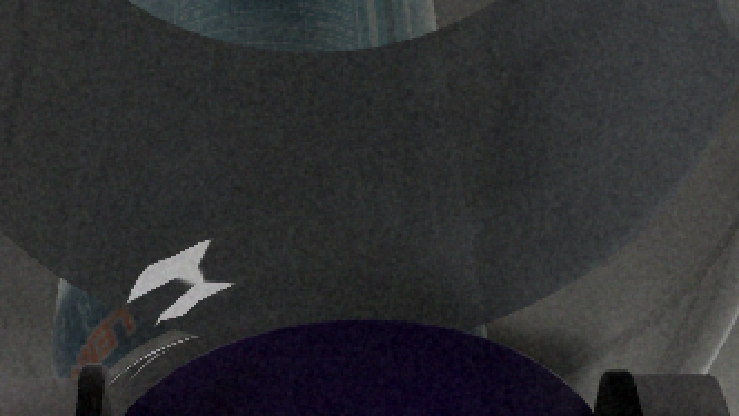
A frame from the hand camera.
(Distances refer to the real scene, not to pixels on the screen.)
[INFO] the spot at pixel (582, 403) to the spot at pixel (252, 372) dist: 2 cm.
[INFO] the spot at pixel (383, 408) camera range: 8 cm.
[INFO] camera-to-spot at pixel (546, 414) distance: 8 cm.
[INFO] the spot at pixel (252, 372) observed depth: 8 cm.
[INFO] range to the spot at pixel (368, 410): 8 cm.
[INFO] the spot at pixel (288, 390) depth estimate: 8 cm.
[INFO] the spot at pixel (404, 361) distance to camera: 8 cm.
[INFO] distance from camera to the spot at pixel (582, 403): 9 cm.
